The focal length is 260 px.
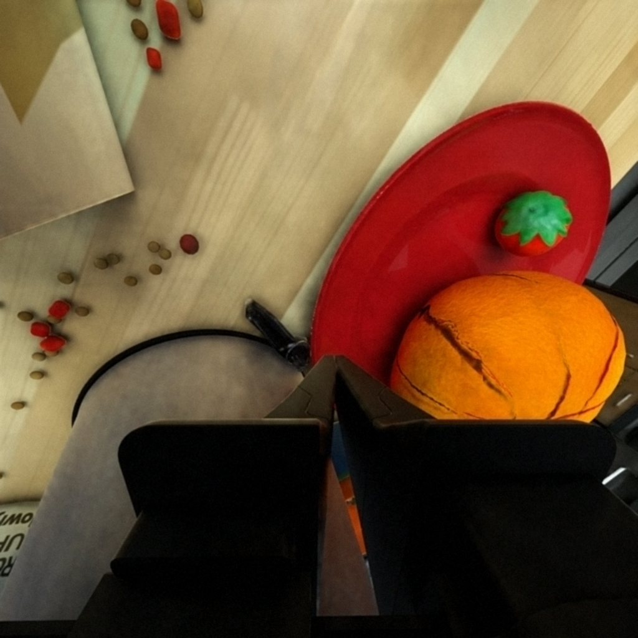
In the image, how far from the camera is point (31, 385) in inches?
5.69

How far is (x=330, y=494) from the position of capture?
117 mm

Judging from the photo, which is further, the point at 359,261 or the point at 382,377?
the point at 382,377

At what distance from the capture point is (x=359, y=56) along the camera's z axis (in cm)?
12.1

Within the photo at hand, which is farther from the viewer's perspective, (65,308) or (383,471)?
(65,308)

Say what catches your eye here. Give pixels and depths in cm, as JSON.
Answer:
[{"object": "toy strawberry", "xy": [542, 212], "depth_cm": 16.3}, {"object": "red sweet", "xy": [167, 23], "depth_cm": 9.3}, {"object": "black elongated clip", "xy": [299, 354], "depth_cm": 18.8}]

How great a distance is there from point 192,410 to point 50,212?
8.6cm

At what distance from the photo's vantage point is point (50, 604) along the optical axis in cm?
7.1

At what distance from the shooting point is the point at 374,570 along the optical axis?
6.2 centimetres

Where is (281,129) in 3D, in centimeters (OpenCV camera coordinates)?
(-1.8, -9.0, 12.5)

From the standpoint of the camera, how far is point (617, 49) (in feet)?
0.531

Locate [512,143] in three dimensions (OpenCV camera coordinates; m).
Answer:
(0.110, -0.100, 0.149)

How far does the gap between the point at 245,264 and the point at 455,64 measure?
5.98 inches

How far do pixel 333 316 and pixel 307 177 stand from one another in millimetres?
80

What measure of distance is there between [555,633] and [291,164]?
15.7 centimetres

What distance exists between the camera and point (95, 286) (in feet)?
0.431

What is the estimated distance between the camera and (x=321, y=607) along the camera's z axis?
78 mm

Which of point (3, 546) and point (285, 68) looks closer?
point (285, 68)
